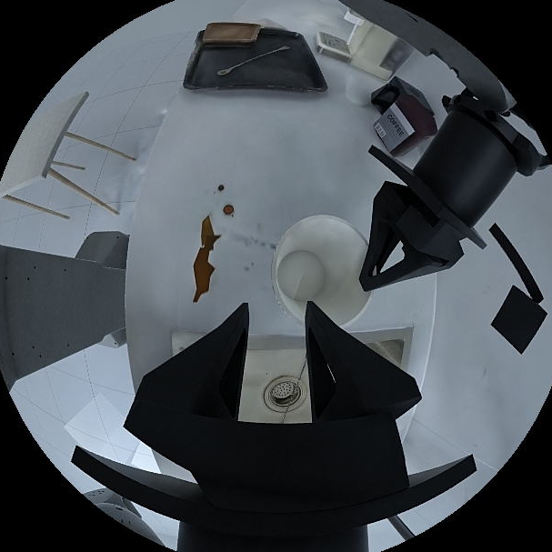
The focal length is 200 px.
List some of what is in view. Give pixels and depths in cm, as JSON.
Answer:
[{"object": "sink drain strainer", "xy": [277, 400], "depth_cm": 46.5}, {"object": "black serving tray", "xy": [258, 71], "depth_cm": 28.7}, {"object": "coffee machine drip tray", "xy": [329, 51], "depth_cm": 30.9}]

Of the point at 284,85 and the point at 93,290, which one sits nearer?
the point at 284,85

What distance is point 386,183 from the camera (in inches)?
4.65

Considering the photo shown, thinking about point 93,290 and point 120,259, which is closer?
point 93,290

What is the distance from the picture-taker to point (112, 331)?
14.89 inches

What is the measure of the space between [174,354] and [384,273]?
0.279 meters

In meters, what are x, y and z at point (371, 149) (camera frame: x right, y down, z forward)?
(0.058, -0.078, 0.098)

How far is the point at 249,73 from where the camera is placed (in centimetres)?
28.3

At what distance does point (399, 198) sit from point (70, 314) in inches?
19.29

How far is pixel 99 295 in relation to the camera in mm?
332

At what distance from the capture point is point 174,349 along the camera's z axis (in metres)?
0.252

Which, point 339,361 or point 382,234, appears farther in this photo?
point 382,234

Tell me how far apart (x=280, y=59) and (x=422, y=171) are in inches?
20.86

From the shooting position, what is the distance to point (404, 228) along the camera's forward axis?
8.8 cm

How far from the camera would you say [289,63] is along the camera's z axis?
0.302 metres

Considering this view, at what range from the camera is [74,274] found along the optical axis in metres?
0.245

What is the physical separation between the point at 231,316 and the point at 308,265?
0.476 feet

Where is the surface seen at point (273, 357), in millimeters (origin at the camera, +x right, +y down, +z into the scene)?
(-7, 190, 446)
